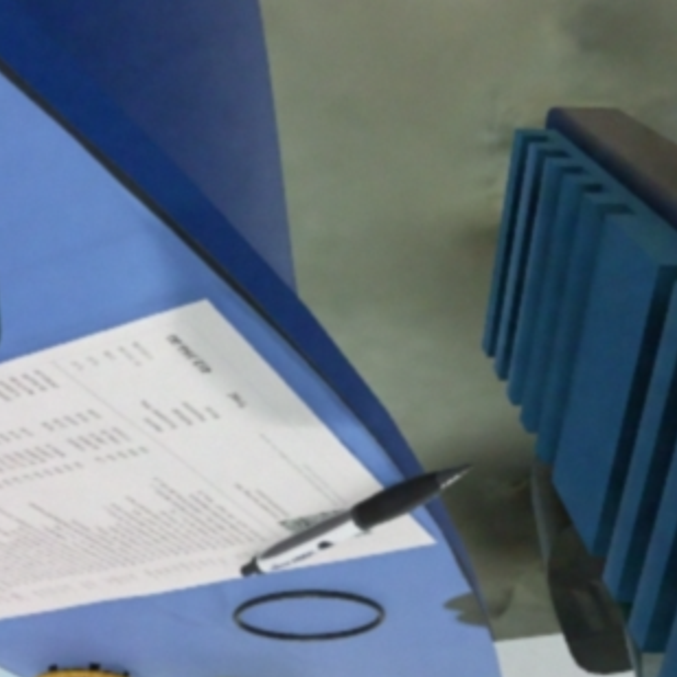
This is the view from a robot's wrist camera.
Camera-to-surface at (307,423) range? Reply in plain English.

Roughly 31.6 centimeters.

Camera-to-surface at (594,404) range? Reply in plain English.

Roughly 6.2 centimeters.

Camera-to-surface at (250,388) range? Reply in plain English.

Roughly 29.5 centimeters.

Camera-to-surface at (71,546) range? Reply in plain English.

Roughly 39.9 centimeters.

